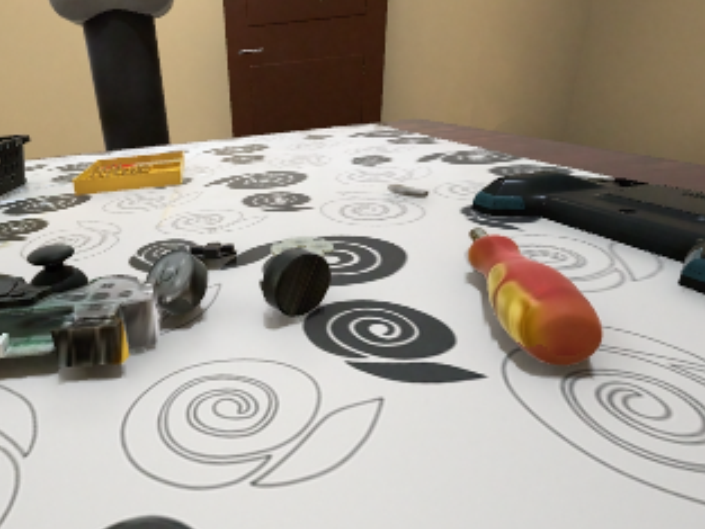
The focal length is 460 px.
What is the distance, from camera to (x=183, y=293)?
0.173m

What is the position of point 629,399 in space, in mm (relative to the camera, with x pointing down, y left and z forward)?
(39, -71, 159)

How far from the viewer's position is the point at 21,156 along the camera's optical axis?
419 mm

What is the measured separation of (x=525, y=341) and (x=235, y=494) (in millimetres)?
103

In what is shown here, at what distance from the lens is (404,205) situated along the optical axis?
34.5 cm

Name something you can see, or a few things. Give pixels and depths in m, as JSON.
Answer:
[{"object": "red bit driver", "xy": [516, 293], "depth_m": 0.176}, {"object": "yellow bit case", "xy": [93, 183], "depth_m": 0.392}, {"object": "controller circuit board", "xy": [111, 318], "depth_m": 0.143}]

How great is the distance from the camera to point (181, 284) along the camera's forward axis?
0.173m

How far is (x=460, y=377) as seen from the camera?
0.161m

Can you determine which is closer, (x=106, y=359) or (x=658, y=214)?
(x=106, y=359)

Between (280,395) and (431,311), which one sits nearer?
(280,395)

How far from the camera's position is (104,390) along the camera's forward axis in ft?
0.444

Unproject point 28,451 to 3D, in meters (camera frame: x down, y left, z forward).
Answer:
(0.054, 0.091, 0.107)

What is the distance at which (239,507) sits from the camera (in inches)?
4.07

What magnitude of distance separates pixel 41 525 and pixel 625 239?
0.909ft

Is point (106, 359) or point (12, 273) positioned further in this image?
point (12, 273)

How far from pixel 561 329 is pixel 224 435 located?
105 mm

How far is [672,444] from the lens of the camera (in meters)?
0.143

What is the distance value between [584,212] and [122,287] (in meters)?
0.242
